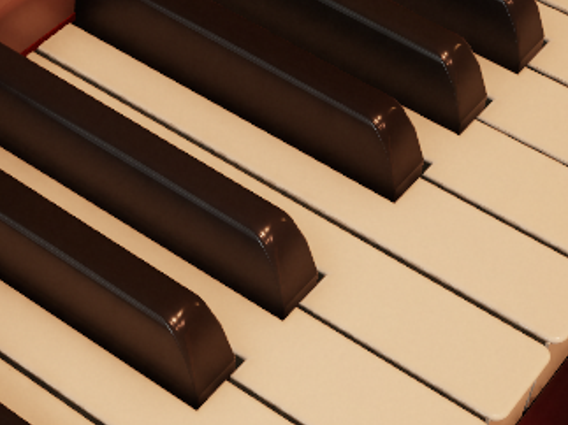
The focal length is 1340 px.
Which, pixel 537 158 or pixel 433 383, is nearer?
pixel 433 383

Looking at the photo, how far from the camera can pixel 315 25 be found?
32.1cm

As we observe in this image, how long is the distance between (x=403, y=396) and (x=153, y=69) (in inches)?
4.25

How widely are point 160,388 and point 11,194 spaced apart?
4.9 centimetres

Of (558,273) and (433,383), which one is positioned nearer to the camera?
(433,383)

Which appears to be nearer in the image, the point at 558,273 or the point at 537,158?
the point at 558,273

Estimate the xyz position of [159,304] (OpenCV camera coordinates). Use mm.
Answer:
(-23, 17, 251)

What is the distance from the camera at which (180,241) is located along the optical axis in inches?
11.05

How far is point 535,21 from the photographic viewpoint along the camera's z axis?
1.073 ft

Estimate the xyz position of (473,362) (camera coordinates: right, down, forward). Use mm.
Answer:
(38, 30, 267)

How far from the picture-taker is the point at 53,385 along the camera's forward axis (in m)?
0.257

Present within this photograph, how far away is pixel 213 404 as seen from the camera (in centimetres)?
25.6

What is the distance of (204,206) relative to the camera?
0.885 feet

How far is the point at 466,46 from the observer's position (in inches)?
12.14

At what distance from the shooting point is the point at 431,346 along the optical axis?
0.883 ft

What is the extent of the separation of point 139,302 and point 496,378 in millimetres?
72

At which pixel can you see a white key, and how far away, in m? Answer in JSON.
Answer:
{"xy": [544, 106], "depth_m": 0.318}
